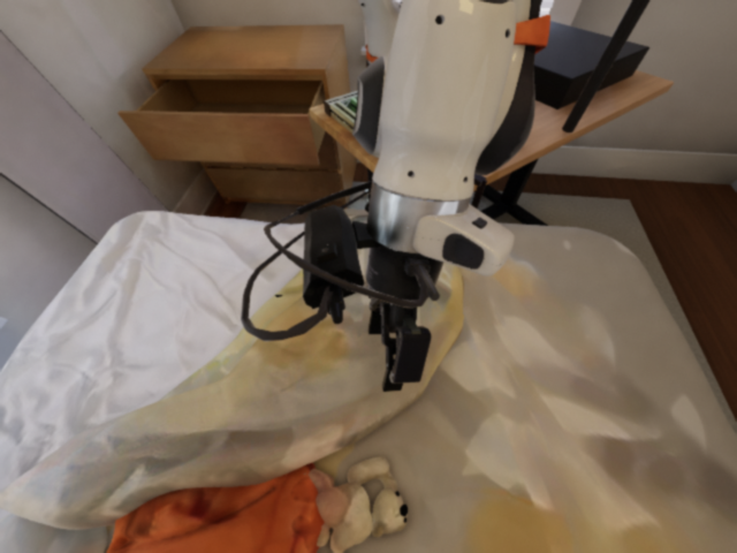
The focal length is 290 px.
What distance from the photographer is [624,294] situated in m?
0.632

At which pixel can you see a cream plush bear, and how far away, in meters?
(350,500), 0.438 meters

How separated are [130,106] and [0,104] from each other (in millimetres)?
531

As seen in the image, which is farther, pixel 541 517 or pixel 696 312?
pixel 696 312

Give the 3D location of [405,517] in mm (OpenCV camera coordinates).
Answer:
(57, 366, 436)

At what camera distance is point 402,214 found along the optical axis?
22.5 cm

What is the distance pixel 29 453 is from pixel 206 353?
1.074 feet

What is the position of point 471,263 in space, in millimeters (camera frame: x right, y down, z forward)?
(79, -10, 220)

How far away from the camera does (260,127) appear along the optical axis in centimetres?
110.2

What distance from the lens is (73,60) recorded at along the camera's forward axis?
1080 mm

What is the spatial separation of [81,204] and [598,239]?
5.563 ft

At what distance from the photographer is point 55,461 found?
15.36 inches

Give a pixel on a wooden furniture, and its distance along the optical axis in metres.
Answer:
[245, 181], 1.694 metres

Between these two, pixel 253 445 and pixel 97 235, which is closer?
pixel 253 445

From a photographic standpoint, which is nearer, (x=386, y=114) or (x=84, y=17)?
(x=386, y=114)

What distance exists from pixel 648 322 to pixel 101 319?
1.202 m

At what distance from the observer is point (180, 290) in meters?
0.705

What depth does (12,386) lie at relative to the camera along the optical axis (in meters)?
0.599

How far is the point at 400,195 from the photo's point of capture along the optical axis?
0.222 meters
